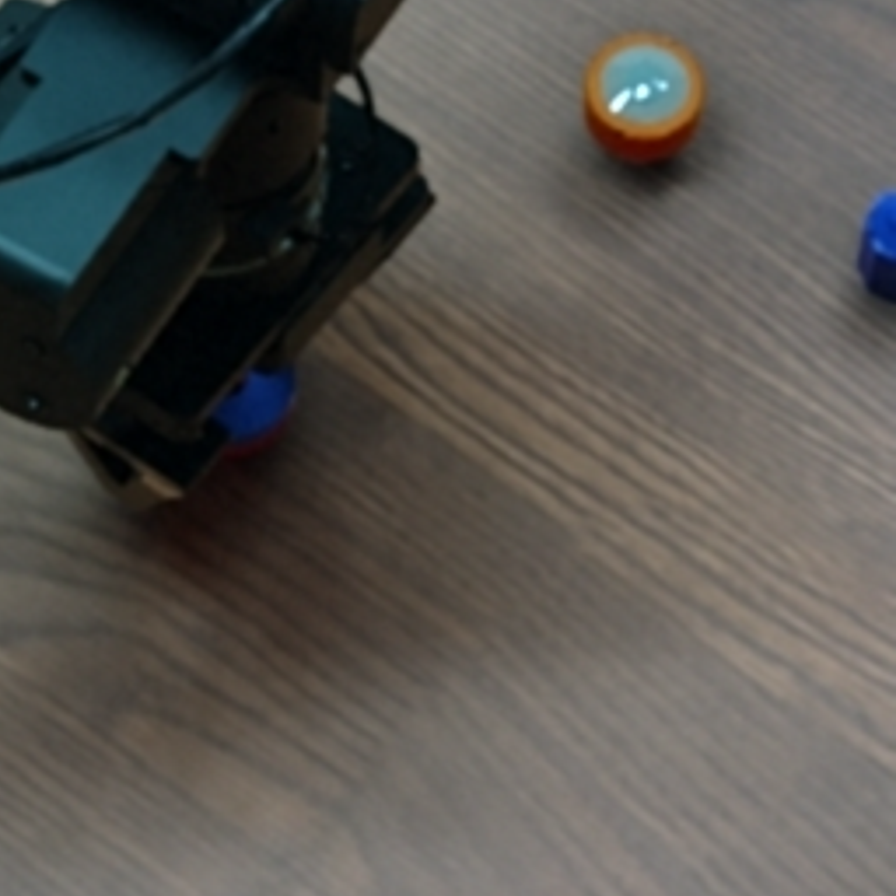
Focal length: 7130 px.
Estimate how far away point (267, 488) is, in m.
1.906
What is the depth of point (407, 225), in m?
1.841
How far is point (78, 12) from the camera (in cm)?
170.3
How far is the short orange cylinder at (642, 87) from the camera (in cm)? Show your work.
Real size ≈ 3.5 cm
Opposite edges: (642, 35), (642, 160)
Apparent size = 160 - 35 = 125 px
Distance = focal length * real size / apparent size = 7130 * 3.5 / 125 = 199.6 cm
